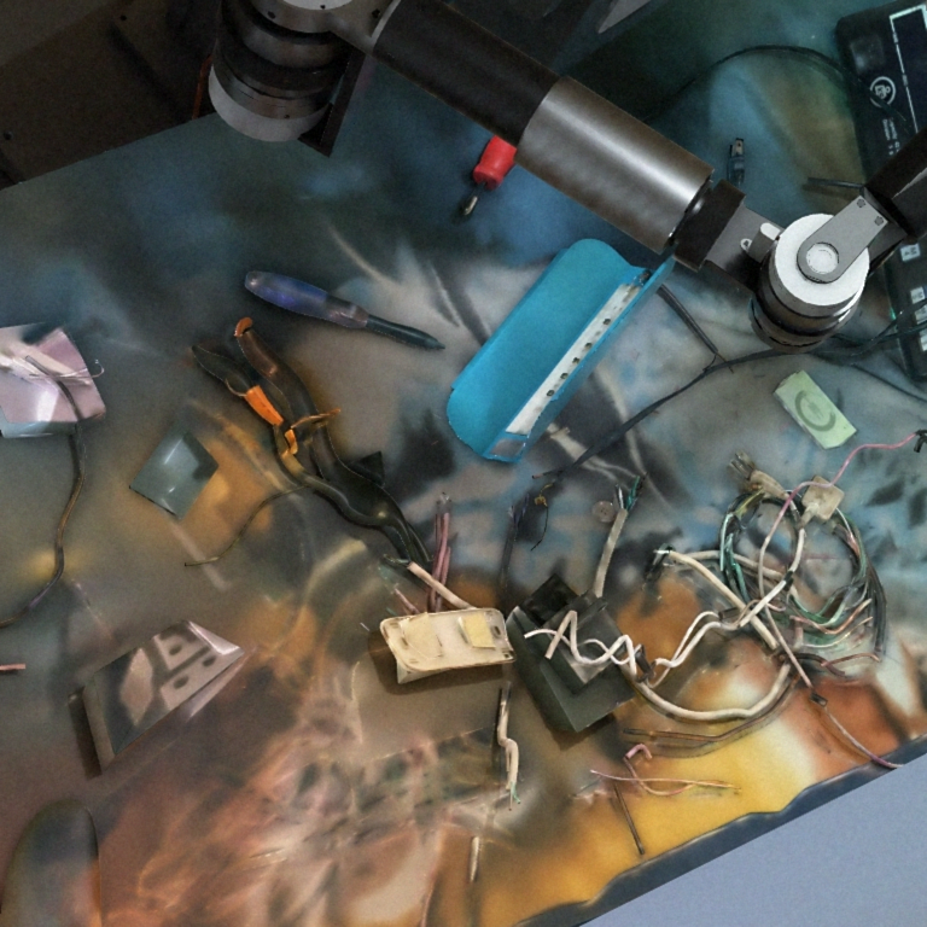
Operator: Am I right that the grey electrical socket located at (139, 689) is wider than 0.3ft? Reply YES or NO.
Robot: NO
